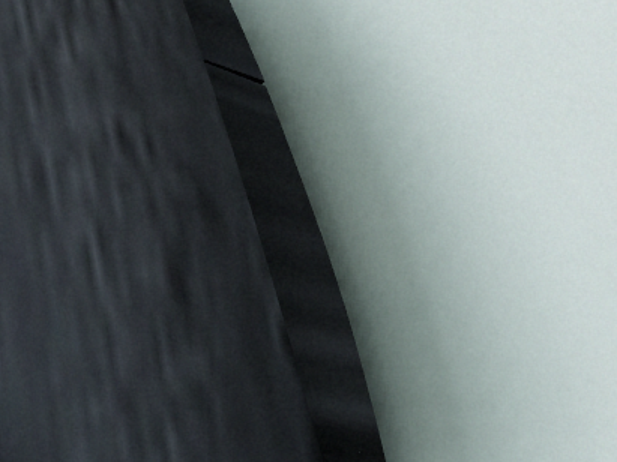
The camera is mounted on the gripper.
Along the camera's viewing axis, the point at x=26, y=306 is 8 cm out.
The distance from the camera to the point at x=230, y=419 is 8 cm.
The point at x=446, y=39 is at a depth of 13 cm.
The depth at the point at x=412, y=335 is 12 cm.
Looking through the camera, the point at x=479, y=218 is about 13 cm away.
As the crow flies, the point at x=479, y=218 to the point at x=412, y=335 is 1 cm.
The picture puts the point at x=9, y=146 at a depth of 8 cm.
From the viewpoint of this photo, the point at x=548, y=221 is 13 cm away.
